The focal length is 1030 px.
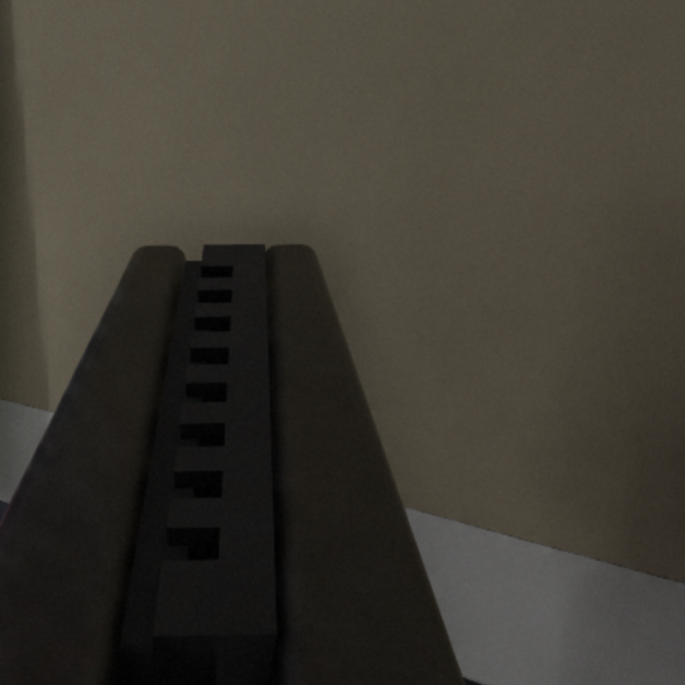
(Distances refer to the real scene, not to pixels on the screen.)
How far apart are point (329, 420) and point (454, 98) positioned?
0.04 metres

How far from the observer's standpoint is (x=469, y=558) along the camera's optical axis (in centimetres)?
8.6

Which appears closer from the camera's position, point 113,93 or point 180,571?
point 180,571

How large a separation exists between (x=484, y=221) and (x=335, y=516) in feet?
0.15

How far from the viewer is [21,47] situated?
0.354 feet

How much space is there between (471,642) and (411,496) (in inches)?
0.51

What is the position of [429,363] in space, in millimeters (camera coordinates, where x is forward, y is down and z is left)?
(85, 2, -7)

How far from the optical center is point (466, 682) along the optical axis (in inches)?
8.09

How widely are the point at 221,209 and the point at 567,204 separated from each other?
3.4 centimetres

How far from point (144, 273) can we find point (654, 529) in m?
0.04

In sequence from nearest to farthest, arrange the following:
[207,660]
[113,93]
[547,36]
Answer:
[207,660]
[547,36]
[113,93]

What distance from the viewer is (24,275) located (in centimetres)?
11.4

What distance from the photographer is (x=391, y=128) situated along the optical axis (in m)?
0.08

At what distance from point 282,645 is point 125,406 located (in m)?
0.02

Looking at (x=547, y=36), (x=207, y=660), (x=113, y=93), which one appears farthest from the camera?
(x=113, y=93)

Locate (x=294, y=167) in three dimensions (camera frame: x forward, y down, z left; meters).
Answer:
(0.090, -0.015, 0.004)

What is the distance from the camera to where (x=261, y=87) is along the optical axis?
90 millimetres

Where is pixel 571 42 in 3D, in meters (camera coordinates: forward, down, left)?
(0.074, -0.021, -0.016)

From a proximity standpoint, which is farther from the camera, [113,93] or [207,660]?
[113,93]

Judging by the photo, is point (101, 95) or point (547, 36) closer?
point (547, 36)

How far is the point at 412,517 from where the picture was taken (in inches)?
3.47

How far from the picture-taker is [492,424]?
8.3cm

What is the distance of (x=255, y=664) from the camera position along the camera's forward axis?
3.3 cm
